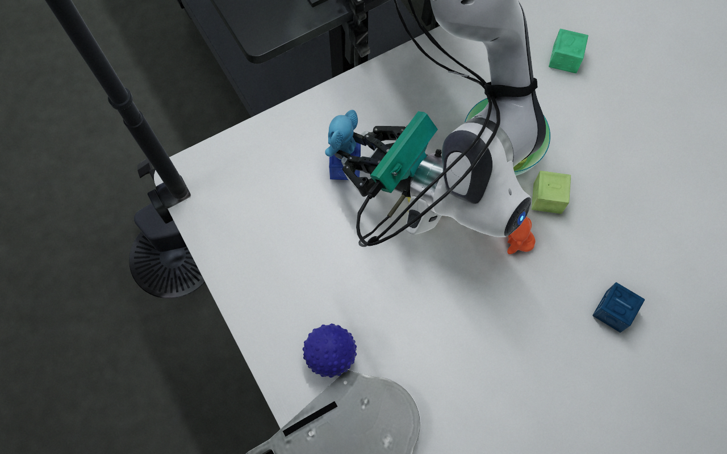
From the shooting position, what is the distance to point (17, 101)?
231.2 centimetres

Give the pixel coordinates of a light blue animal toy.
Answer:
(338, 131)

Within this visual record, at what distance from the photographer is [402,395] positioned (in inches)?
49.72

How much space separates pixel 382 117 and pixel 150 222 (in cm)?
87.0

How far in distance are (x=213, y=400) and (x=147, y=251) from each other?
451 millimetres

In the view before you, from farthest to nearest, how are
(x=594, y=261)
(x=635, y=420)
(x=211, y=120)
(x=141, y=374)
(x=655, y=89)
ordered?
(x=211, y=120) → (x=141, y=374) → (x=655, y=89) → (x=594, y=261) → (x=635, y=420)

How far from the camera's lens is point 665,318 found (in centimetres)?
132.9

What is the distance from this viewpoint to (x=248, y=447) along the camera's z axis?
6.462ft

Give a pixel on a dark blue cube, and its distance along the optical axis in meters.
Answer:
(618, 313), 1.277 meters

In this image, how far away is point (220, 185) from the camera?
1413mm

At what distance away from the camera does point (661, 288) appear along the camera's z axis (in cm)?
134.7

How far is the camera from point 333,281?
135.1 cm

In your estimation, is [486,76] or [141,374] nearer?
[486,76]

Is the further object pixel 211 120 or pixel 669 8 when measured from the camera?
pixel 211 120

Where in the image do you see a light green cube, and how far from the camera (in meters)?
(556, 188), 1.353 meters

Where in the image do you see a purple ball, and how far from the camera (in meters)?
[322,358], 1.225 meters

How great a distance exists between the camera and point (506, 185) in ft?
3.686

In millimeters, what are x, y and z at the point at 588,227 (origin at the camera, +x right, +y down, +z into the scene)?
(398, 1, 1385)

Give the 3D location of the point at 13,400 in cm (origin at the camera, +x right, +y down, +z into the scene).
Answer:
(-89.8, 44.7, 201.0)

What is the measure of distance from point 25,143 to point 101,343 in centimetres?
65.3

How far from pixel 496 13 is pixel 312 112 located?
547mm
